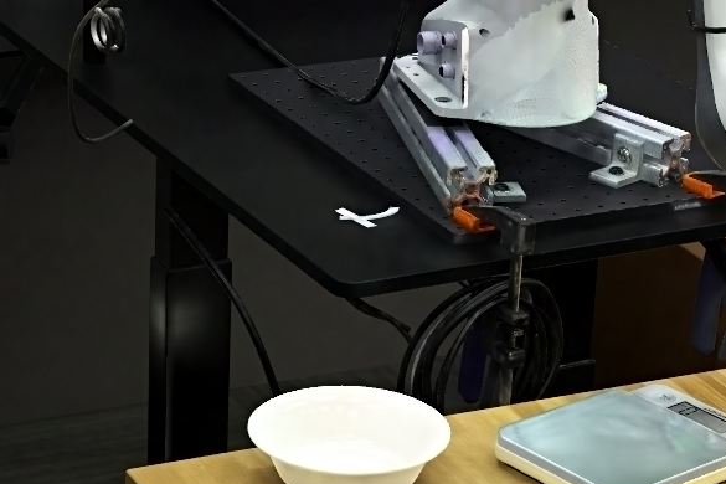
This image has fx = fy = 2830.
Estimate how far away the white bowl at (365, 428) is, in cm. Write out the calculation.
Physical size ≈ 14.5 cm
Edges: (258, 446), (445, 446)
Size in pixels = 445 − 258 = 187 px
Distance from the camera = focal length × physical size / size in pixels = 2830 × 14.5 / 187 = 219.4 cm
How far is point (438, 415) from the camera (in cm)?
226.1
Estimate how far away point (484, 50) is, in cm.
262.0
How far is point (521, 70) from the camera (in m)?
2.62
